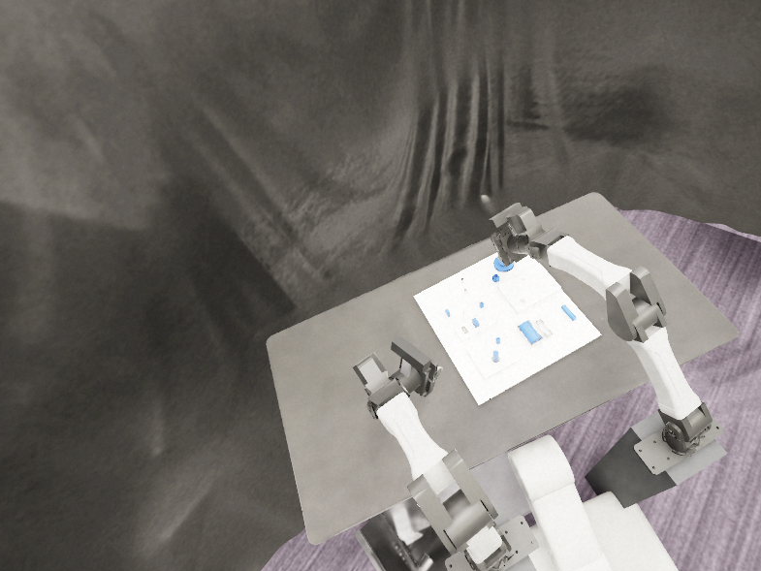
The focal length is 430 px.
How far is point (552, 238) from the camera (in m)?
0.995
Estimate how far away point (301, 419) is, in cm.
117.5
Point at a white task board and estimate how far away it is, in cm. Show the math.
Position in the image: (536, 291)
Edges: (446, 350), (559, 286)
Size in pixels = sqrt((559 - 446)^2 + (350 - 286)^2) = 130 px
True size: about 38.0 cm
Distance = focal length * true size / size in pixels = 430 * 38.0 / 130 = 125.7 cm
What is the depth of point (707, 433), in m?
0.978
